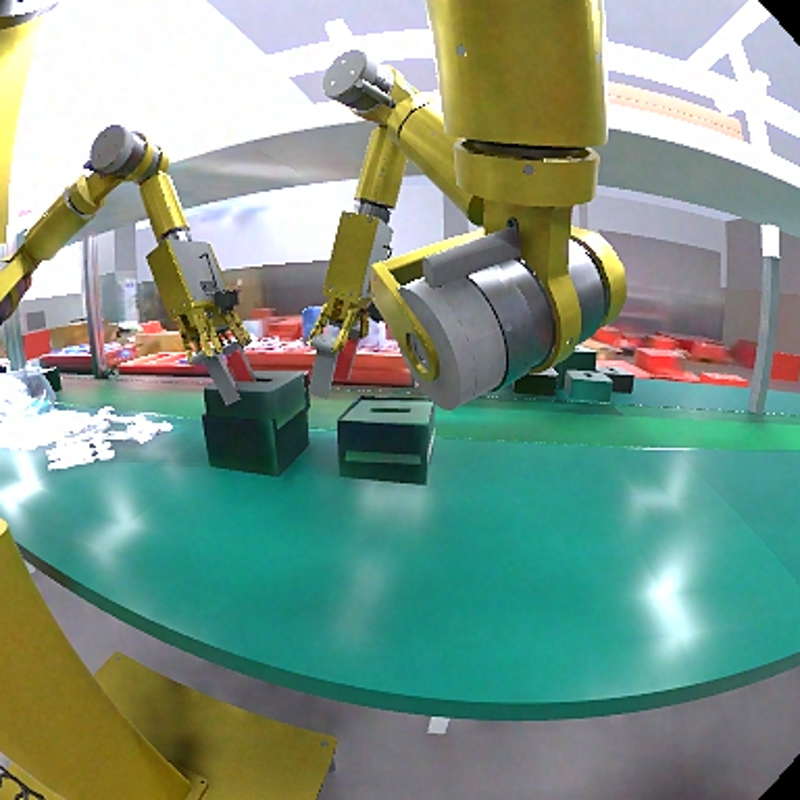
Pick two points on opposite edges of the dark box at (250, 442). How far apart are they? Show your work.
Actual size: about 14.3 cm
Edge pixels: (206, 450), (307, 433)
Size in the image = sqrt((307 - 206)^2 + (450 - 433)^2) = 102 px
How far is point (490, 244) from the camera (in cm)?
17.8
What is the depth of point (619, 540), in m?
0.303
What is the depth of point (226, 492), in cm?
42.9
